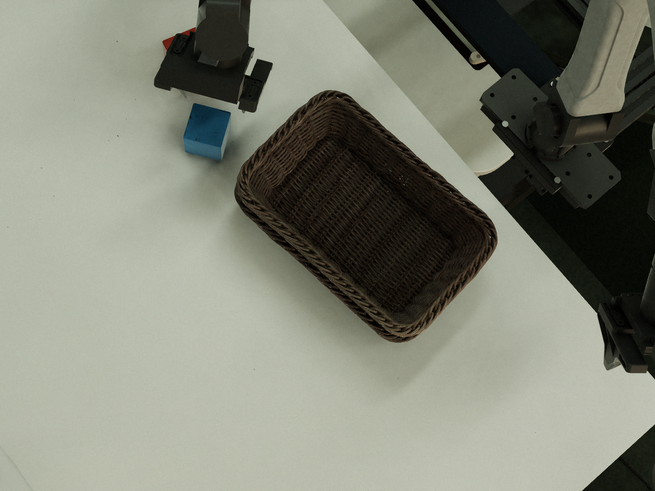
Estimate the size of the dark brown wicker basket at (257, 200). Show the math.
True size ≈ 30.0 cm
Opposite edges: (275, 131), (459, 292)
Size in the image = sqrt((459 - 275)^2 + (292 - 131)^2) = 244 px
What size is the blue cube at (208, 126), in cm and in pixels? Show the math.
True size ≈ 6.8 cm
Opposite edges: (201, 155), (213, 107)
Size in the image = sqrt((213 - 201)^2 + (155 - 107)^2) = 49 px
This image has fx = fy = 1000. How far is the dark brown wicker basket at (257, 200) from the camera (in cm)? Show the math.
Depth = focal length * true size / size in the image = 1000 * 30.0 / 244 = 123.0 cm
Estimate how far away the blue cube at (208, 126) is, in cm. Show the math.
Depth = focal length * true size / size in the image = 1000 * 6.8 / 49 = 138.8 cm
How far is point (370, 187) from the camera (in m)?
1.287
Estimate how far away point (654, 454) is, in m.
2.029
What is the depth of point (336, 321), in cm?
127.9
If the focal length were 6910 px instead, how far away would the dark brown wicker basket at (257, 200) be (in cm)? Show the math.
Depth = focal length * true size / size in the image = 6910 * 30.0 / 244 = 849.6 cm
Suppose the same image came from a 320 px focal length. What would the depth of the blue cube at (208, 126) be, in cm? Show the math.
Depth = focal length * true size / size in the image = 320 * 6.8 / 49 = 44.4 cm
